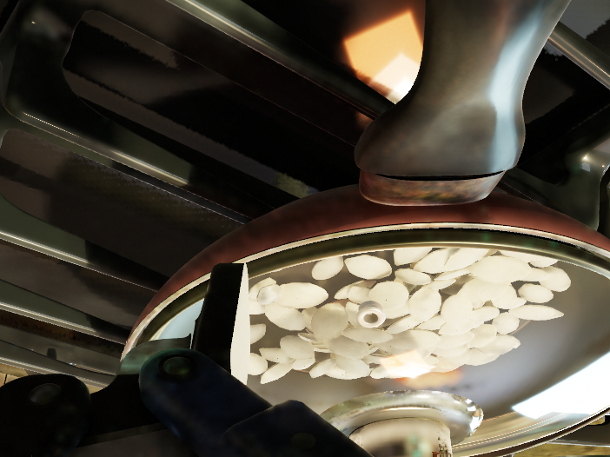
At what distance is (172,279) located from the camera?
9.31 inches

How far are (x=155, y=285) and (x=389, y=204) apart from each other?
0.422 ft

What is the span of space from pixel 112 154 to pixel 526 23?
145 millimetres

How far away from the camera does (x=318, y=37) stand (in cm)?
27.3

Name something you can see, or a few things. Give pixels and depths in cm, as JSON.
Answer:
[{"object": "frying pan", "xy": [420, 178], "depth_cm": 19.4}, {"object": "grate", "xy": [44, 109], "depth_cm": 22.6}]

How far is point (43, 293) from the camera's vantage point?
0.413 meters

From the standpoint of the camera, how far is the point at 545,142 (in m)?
0.323

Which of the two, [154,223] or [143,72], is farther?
[154,223]

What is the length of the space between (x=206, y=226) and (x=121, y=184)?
0.048 meters

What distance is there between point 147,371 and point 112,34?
18.8cm

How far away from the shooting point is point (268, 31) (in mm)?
205

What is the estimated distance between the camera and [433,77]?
0.503 ft

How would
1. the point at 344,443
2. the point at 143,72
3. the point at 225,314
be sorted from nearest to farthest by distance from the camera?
the point at 344,443
the point at 225,314
the point at 143,72

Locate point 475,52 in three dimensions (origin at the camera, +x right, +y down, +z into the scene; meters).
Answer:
(0.032, -0.033, 0.141)

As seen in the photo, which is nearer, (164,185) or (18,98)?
(18,98)

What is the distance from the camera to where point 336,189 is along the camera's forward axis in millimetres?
250

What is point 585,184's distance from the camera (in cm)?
28.7

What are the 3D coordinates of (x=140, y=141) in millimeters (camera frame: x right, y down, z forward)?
(-54, -29, 245)
